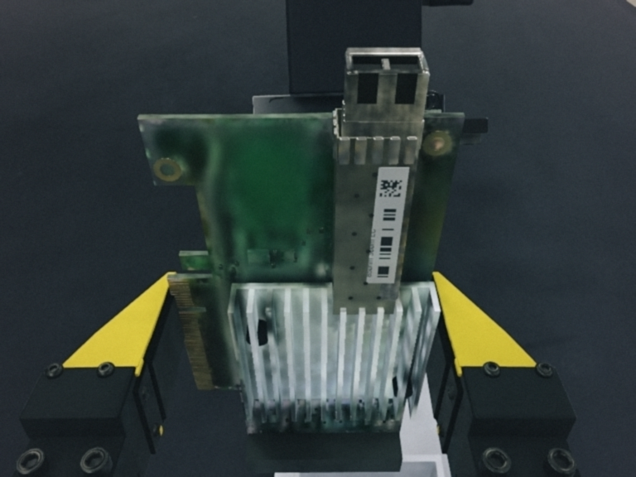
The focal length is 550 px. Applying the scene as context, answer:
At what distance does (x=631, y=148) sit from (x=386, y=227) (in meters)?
0.38

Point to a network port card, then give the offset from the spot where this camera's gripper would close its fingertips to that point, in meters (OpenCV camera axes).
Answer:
(273,269), offset (-0.006, -0.011, -0.019)

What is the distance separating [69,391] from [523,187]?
13.58 inches

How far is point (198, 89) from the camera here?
487 mm

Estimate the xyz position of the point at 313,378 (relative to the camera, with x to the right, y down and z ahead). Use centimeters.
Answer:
(-0.1, 4.1, 15.9)

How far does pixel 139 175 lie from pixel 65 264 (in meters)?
0.09

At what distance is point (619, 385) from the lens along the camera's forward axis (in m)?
0.28

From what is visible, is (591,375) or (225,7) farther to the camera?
(225,7)

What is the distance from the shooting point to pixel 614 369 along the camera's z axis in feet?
0.94

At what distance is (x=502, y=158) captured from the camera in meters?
0.41

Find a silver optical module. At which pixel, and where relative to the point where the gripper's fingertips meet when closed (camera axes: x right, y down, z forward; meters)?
(395, 92), offset (0.017, -0.043, -0.062)

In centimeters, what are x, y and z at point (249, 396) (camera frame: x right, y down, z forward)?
(-2.0, 4.5, 15.7)

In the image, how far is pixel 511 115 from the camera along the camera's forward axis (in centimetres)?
44.9

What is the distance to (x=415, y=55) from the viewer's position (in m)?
0.09

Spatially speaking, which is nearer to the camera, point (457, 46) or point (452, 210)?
point (452, 210)

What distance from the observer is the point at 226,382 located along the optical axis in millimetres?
168

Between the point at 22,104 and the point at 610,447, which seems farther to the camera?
the point at 22,104

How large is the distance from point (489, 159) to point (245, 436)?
0.27m

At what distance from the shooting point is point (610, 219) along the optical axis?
363 mm
